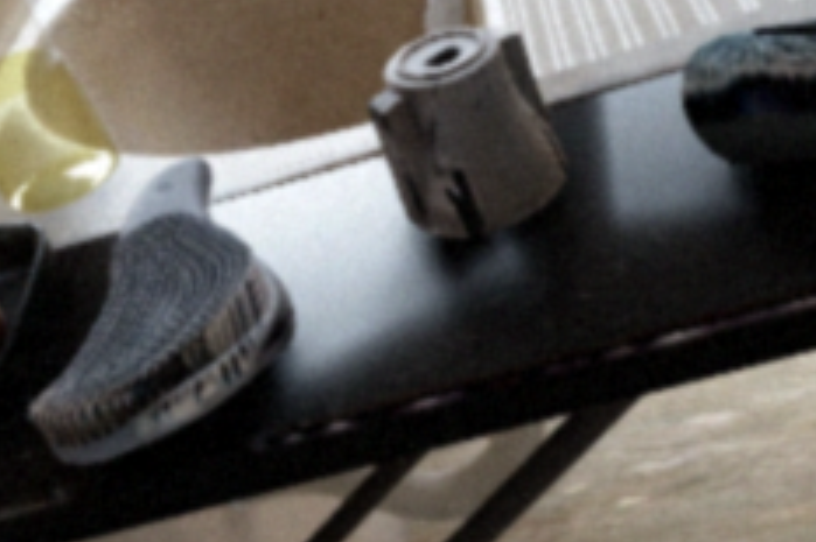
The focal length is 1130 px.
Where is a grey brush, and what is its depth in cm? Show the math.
Position in the image: (190, 298)
Endpoints: (31, 405), (245, 245)
Size in pixels = √((245 − 31)² + (405 − 245)²) = 267 px
Physical size ≈ 8.3 cm
Depth = focal length × physical size / size in pixels = 1130 × 8.3 / 267 = 35.1 cm
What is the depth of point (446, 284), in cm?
38.5
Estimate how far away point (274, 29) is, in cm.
90.5
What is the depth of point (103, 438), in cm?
33.0
